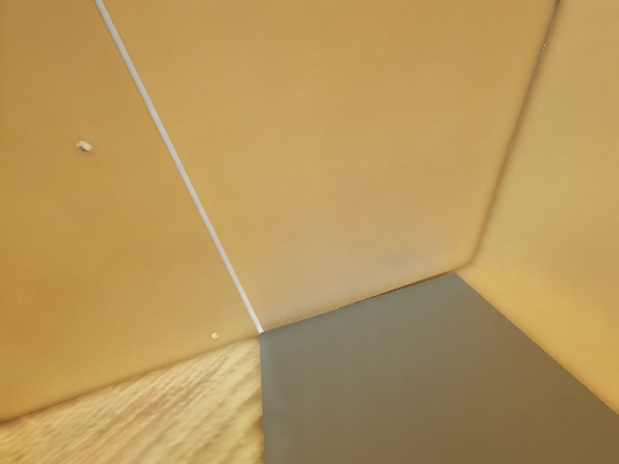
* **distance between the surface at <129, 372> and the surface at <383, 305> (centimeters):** 32.2
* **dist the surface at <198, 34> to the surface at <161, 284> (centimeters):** 20.7
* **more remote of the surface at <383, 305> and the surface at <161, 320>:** surface at <383, 305>
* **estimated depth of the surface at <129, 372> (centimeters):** 26.8
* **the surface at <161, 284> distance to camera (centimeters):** 21.8
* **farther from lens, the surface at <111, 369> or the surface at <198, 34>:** surface at <111, 369>
